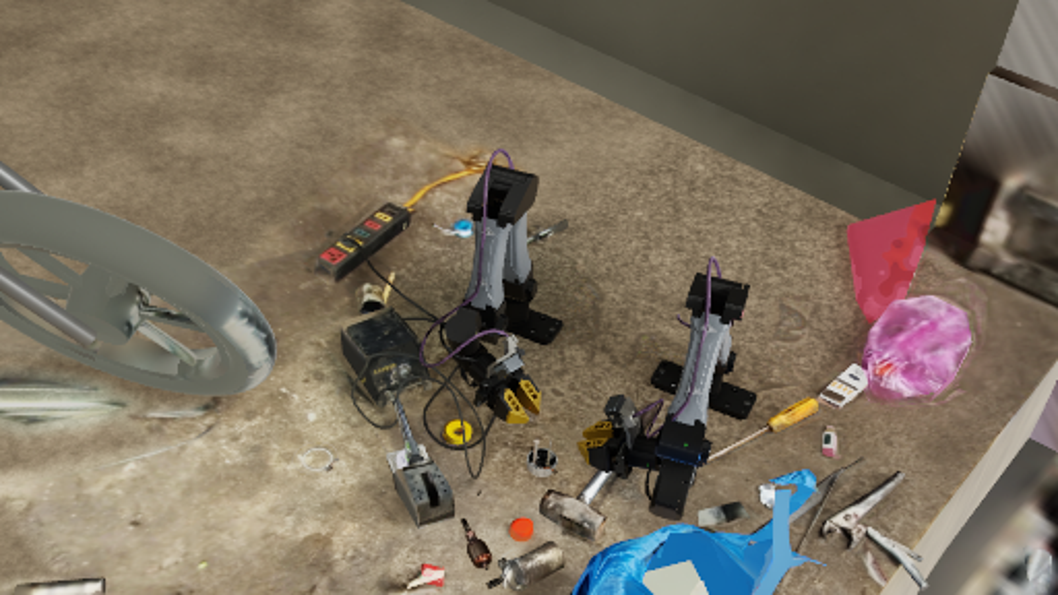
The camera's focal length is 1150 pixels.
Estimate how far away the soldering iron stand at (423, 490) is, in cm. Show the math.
Physical size ≈ 11.7 cm
Edges: (409, 460), (439, 522)
Size in pixels = √((439 − 409)² + (522 − 460)²) = 69 px
Distance = focal length × physical size / size in pixels = 1150 × 11.7 / 69 = 195.0 cm
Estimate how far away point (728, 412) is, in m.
2.190
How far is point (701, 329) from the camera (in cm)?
182.6
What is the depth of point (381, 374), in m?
2.149
